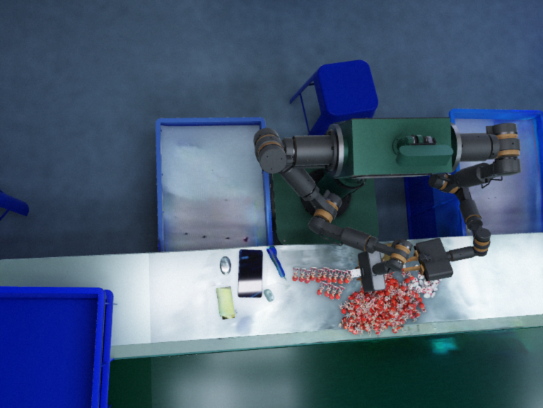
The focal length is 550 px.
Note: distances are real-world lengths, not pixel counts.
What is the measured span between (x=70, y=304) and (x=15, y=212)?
1.139 m

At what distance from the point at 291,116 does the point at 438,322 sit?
1383 millimetres

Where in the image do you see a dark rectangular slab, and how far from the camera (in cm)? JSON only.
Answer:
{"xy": [254, 279], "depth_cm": 200.5}

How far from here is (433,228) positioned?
2.680m

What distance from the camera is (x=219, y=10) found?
9.953 ft

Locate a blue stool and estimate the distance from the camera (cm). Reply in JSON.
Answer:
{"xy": [338, 83], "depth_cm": 254.2}

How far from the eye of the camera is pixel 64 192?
2.721 metres

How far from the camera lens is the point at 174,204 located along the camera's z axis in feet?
7.373

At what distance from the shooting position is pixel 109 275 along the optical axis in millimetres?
1949

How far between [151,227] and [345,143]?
4.477 feet

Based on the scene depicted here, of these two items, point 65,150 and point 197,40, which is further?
point 197,40

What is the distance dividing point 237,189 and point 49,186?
3.442 feet

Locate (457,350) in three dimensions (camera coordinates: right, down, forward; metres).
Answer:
(0.704, 0.552, 2.072)

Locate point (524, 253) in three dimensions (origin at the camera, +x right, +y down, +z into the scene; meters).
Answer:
(1.010, 0.196, 2.186)

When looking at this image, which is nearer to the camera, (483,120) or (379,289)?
(379,289)

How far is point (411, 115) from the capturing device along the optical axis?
3.068m

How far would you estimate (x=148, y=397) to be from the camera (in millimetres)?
1888

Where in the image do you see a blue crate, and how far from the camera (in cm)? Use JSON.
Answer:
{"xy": [173, 122], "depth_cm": 227.5}

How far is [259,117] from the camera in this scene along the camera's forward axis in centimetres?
232.3

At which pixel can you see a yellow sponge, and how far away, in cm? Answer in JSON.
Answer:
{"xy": [225, 302], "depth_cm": 197.5}

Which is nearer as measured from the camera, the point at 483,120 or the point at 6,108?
the point at 483,120
